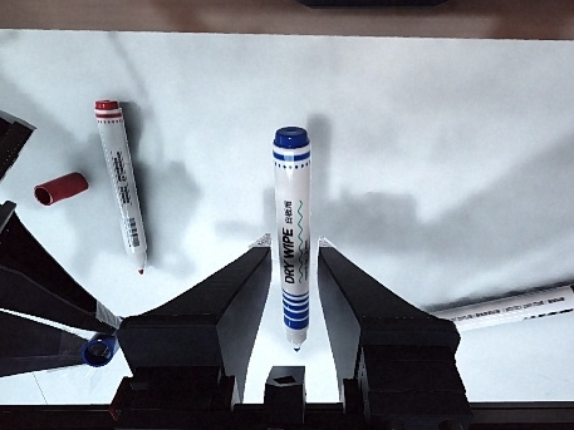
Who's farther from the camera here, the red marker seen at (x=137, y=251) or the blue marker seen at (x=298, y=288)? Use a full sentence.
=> Of the red marker seen at (x=137, y=251) and the blue marker seen at (x=298, y=288), the one farther from the camera is the red marker.
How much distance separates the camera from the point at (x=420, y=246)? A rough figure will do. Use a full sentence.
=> The point at (x=420, y=246) has a depth from the camera of 22 cm.
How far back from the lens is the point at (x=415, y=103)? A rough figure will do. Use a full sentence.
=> From the viewpoint of this photo, the point at (x=415, y=103) is 18 cm away.
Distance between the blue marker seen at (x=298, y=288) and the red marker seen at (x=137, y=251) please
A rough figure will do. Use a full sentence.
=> The direct distance between the blue marker seen at (x=298, y=288) and the red marker seen at (x=137, y=251) works out to 16 cm.
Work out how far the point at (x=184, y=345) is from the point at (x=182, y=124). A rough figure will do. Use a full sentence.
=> A straight line from the point at (x=184, y=345) to the point at (x=182, y=124) would be 17 cm long.
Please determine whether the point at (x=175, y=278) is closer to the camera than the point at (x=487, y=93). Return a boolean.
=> False
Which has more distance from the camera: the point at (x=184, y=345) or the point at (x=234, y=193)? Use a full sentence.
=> Of the point at (x=234, y=193) and the point at (x=184, y=345), the more distant from the viewpoint is the point at (x=234, y=193).
